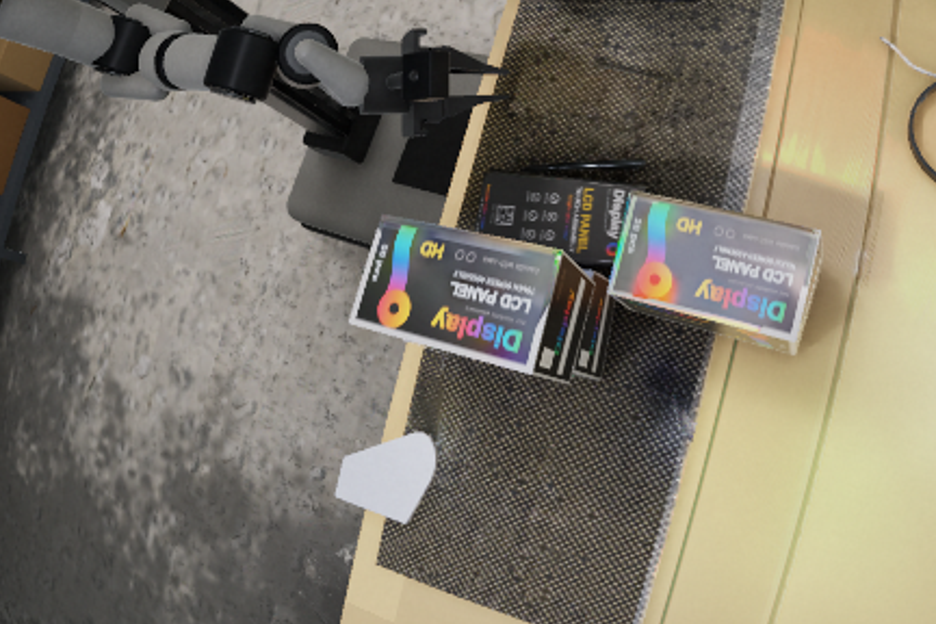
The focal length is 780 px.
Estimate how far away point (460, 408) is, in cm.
84.4
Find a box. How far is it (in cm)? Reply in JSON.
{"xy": [495, 302], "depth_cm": 62.8}
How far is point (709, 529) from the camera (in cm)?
74.9
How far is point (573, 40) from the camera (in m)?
0.873
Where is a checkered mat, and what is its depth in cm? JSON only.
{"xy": [495, 512], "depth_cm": 81.4}
